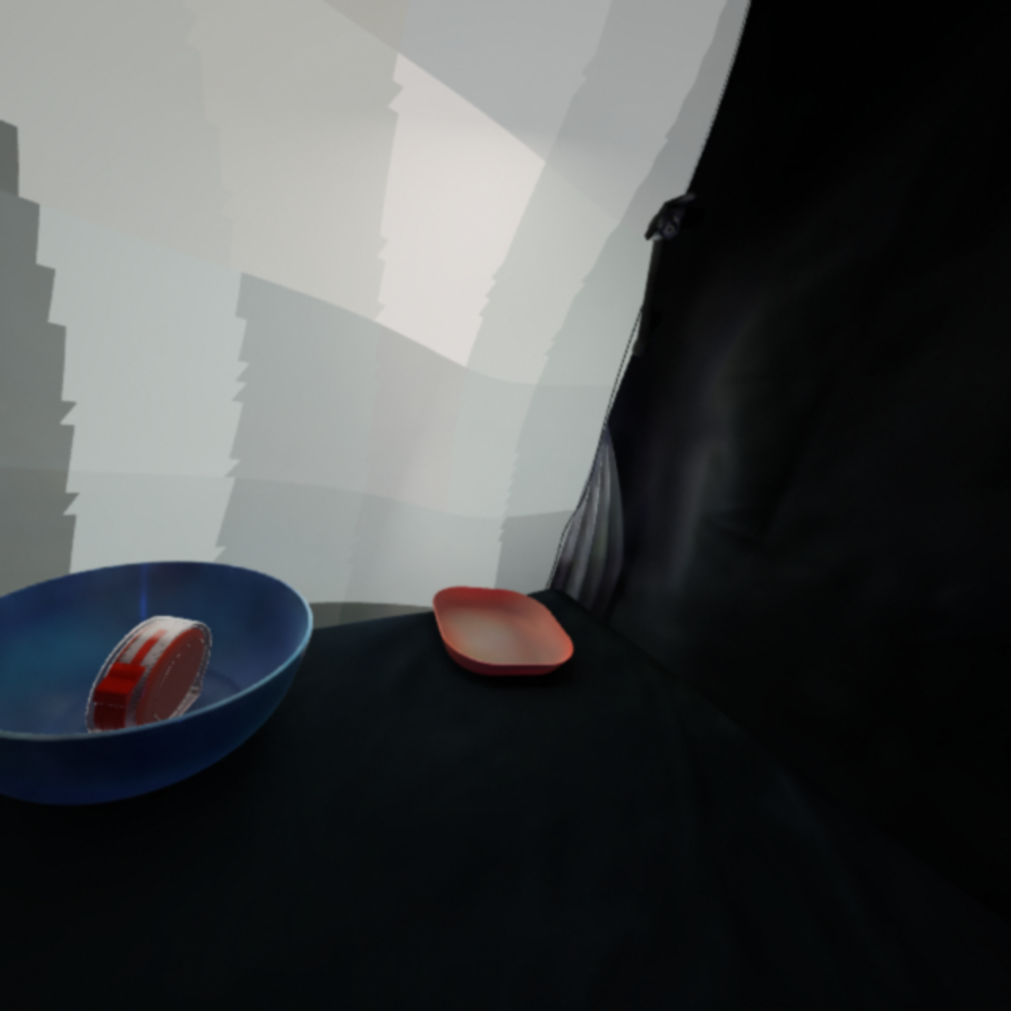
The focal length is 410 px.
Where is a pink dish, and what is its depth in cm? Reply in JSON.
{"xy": [488, 645], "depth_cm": 39.5}
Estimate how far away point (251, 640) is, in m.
0.282
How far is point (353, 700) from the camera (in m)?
0.293
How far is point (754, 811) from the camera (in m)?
0.289
